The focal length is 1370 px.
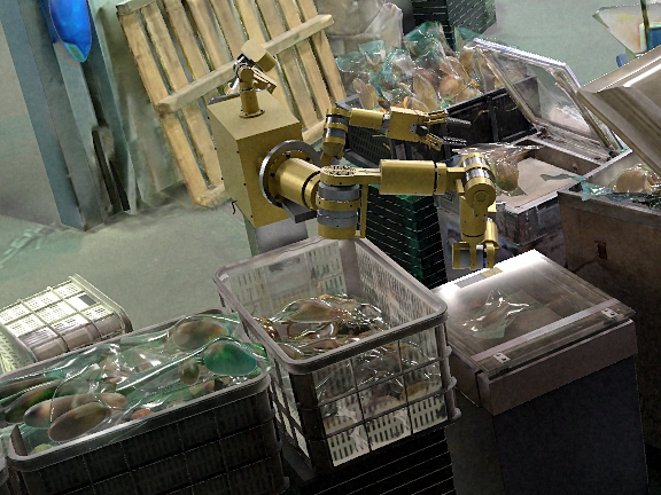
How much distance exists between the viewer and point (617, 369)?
358.0cm

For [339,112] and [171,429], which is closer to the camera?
[171,429]

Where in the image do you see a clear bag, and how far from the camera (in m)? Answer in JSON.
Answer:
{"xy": [585, 186], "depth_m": 3.811}

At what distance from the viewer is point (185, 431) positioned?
10.066 ft

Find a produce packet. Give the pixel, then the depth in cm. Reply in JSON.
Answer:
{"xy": [82, 411], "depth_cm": 302.0}

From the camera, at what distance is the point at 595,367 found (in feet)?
11.60

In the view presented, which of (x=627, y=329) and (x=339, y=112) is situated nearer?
(x=627, y=329)

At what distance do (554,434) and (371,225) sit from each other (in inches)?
59.92

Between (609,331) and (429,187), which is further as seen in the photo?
(609,331)

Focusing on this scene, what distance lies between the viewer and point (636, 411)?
365.8 cm

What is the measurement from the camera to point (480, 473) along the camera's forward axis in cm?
368.1

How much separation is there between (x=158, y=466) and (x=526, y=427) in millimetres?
988

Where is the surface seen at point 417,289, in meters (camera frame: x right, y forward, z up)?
(0.211, 3.348, -0.102)

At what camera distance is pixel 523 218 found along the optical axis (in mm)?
4233

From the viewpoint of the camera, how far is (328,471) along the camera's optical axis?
10.658ft

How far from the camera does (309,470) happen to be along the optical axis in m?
3.28

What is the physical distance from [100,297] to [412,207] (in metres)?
1.09

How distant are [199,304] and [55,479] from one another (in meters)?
2.46

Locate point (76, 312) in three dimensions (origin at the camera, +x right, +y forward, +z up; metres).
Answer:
(-0.785, 4.242, -0.200)
